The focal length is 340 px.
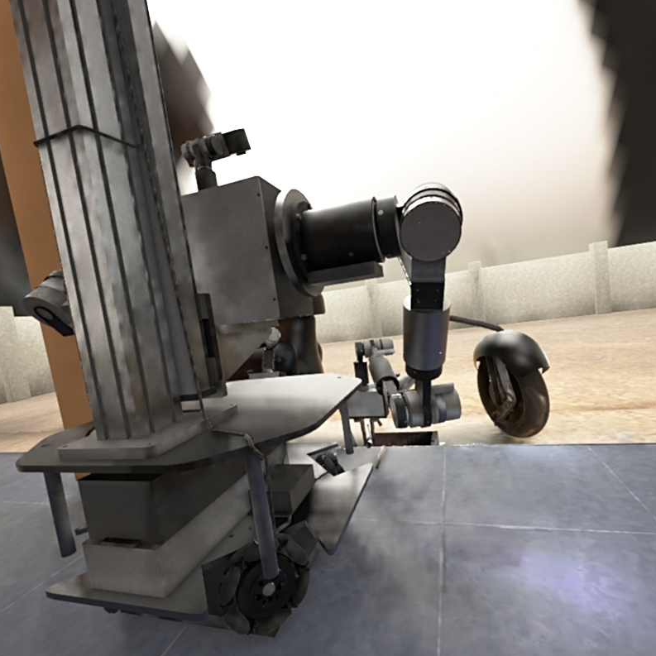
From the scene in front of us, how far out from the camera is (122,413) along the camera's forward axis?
484mm

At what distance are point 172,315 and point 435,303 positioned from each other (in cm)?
42.5

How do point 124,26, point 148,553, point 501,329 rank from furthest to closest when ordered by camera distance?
point 501,329 → point 124,26 → point 148,553

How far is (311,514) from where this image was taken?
574 mm

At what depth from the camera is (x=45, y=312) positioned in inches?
33.26

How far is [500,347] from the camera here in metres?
1.36

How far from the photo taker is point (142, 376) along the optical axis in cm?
49.7

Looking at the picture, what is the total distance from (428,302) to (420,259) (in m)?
0.07

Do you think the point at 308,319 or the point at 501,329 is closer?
the point at 501,329

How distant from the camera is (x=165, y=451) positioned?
45.3 cm

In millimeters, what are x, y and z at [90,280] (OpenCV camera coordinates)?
(-310, -59, 482)

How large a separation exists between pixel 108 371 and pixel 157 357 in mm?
61

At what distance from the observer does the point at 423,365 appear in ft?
2.07

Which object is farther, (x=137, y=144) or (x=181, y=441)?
(x=137, y=144)

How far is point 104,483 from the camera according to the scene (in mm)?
477

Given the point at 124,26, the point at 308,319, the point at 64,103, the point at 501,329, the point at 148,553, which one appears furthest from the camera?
the point at 308,319

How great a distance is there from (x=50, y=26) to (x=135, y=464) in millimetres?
556

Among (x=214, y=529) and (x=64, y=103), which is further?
(x=214, y=529)

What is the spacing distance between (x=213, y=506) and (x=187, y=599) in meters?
0.12

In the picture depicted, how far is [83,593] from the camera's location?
48.0 cm

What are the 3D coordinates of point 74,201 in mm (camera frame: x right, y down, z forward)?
(-324, -161, 479)

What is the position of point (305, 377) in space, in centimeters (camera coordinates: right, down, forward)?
(-4.8, 13.3, 87.0)

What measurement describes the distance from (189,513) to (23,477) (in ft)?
4.55
